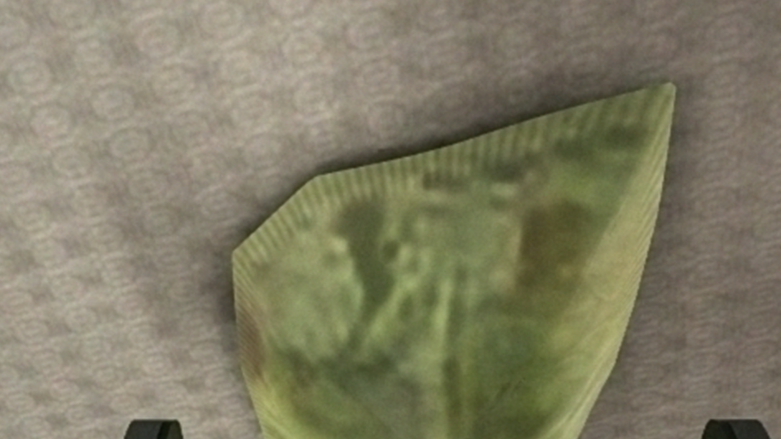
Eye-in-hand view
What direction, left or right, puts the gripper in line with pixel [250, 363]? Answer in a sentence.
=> It's left for pixel [250, 363].
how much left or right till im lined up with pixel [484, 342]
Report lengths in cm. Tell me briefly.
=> 0.7cm right, approximately.
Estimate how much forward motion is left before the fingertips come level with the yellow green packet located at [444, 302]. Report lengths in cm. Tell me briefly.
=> About 0.9cm, forward only.
